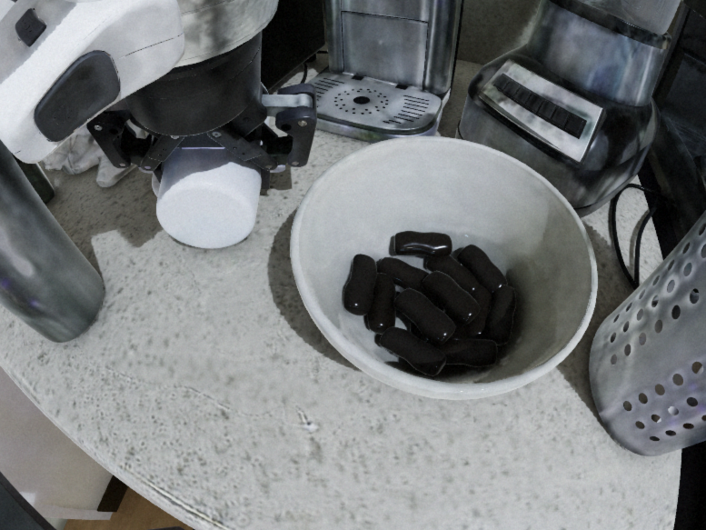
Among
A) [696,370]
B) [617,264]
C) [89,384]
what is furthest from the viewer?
[617,264]

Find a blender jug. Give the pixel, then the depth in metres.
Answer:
(613, 23), 0.175 metres

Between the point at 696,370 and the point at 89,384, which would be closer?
the point at 696,370

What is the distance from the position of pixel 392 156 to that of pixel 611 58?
200 millimetres

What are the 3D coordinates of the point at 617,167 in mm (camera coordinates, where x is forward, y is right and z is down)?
(241, 225, -78)

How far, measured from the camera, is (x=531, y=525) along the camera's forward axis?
0.495 feet

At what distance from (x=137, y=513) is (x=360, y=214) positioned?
1164mm

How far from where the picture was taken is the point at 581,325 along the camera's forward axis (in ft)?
0.450

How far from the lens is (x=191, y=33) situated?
0.294 ft

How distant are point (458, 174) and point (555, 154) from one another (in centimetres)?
9.1

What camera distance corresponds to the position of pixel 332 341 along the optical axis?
5.55 inches

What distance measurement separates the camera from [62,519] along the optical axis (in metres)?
0.685

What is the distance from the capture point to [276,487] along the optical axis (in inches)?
6.72

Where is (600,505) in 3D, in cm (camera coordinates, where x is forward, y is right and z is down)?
(15.0, 15.1, 14.9)

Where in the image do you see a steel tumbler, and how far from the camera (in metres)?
(22, 235), 0.147 metres

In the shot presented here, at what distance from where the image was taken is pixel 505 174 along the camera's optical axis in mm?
208

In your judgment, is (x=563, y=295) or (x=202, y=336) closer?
(x=563, y=295)

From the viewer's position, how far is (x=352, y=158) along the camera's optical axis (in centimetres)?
20.0

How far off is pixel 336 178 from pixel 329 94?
0.693 ft
